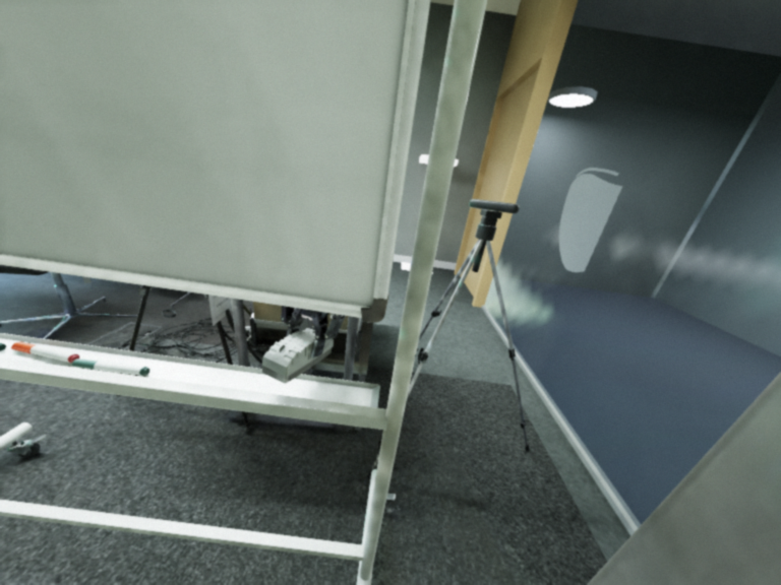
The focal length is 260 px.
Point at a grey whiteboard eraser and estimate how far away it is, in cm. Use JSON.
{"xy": [297, 345], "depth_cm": 46.8}
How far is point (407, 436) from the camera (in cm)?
119.7
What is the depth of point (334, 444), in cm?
111.4
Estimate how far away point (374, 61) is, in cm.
26.9
